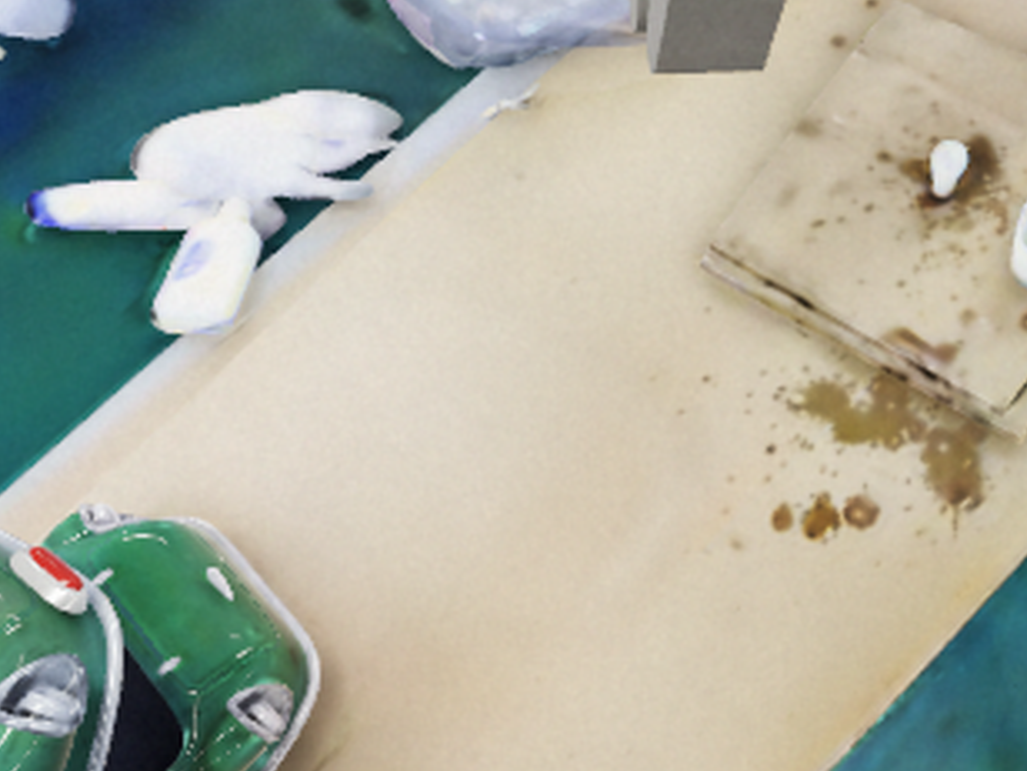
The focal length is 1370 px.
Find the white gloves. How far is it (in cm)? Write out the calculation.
Location: (251, 145)
Edge pixels: (170, 188), (396, 141)
Apparent span = √((396 - 170)² + (188 - 141)²) = 231 px
Physical span ≈ 10.9 cm
Depth = focal length · physical span / apparent span = 1370 · 10.9 / 231 = 64.6 cm
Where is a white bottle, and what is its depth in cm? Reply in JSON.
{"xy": [181, 305], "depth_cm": 61.7}
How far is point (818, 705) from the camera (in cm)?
50.1
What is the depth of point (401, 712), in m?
0.523
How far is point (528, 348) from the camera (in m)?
0.590
